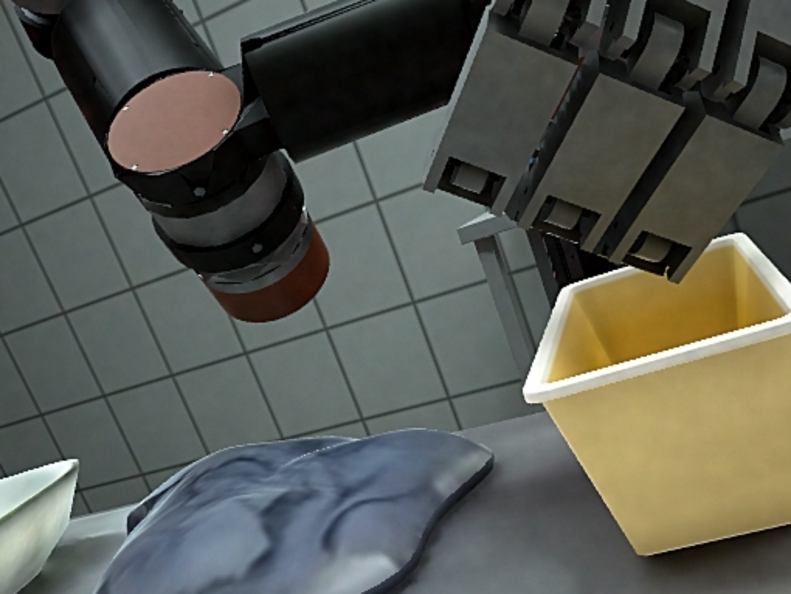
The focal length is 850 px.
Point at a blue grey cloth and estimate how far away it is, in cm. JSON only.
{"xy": [312, 517], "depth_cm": 29.0}
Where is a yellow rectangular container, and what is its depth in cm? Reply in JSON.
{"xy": [673, 455], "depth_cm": 21.6}
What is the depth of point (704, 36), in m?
0.223
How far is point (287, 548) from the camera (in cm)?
27.7
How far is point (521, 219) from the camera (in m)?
0.264
